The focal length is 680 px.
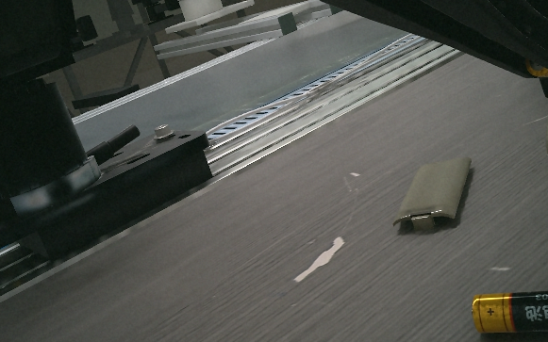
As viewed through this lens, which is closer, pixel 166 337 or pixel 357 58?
pixel 166 337

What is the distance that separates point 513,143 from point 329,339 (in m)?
0.16

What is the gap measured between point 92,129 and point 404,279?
24.43 inches

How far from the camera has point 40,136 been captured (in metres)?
0.36

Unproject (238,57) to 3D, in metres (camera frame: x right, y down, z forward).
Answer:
(-0.052, -0.165, 0.995)

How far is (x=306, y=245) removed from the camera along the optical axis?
283 millimetres

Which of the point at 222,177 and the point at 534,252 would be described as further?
the point at 222,177

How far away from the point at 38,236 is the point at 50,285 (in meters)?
0.05

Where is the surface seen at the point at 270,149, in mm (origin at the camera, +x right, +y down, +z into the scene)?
(-2, -14, 447)

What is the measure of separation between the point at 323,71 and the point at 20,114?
0.36m

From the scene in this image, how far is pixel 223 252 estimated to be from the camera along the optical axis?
0.30m

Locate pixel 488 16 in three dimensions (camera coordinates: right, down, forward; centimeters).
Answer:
(5.6, -4.0, 17.8)

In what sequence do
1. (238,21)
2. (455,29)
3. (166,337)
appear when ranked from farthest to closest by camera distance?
(238,21), (166,337), (455,29)

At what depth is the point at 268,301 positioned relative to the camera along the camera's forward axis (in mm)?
246

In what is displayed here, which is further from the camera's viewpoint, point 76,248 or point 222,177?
point 222,177

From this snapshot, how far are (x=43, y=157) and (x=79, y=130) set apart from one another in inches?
18.38

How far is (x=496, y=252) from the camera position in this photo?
0.744 ft

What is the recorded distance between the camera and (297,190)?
13.88 inches

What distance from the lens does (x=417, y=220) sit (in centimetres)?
26.0

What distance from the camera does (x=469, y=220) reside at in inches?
10.06

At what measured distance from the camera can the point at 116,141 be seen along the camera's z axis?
41.2 centimetres

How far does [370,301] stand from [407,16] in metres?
0.09

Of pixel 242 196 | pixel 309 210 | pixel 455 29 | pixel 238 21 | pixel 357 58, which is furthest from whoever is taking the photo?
pixel 238 21
